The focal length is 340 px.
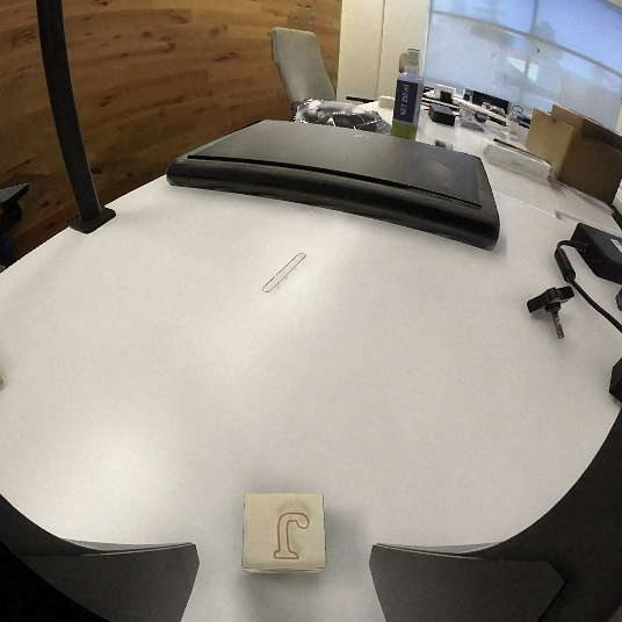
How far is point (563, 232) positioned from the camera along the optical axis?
375mm

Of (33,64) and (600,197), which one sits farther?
(33,64)

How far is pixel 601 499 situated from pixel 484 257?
0.314m

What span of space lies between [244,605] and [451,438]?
0.425 ft

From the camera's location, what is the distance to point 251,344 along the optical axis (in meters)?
0.202

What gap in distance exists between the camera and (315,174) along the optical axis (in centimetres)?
33.8

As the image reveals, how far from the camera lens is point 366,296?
0.792 ft

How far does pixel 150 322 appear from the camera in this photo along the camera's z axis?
0.210 meters

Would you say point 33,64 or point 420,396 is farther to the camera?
point 33,64

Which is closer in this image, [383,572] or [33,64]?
[383,572]

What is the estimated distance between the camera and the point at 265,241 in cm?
28.8

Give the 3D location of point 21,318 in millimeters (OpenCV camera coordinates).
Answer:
(-233, 4, 203)

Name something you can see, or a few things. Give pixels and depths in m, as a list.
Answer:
- small letter block (291, 547): 0.096 m
- large carton (572, 147): 0.528 m
- black cable (564, 262): 0.283 m
- chair (294, 59): 1.211 m

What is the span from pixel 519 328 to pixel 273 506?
218mm

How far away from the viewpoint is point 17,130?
100.5 centimetres

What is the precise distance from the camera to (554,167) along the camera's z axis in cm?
61.2

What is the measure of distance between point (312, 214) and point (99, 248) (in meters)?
0.214

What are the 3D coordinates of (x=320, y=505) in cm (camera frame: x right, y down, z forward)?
(0.4, 7.0, 10.8)
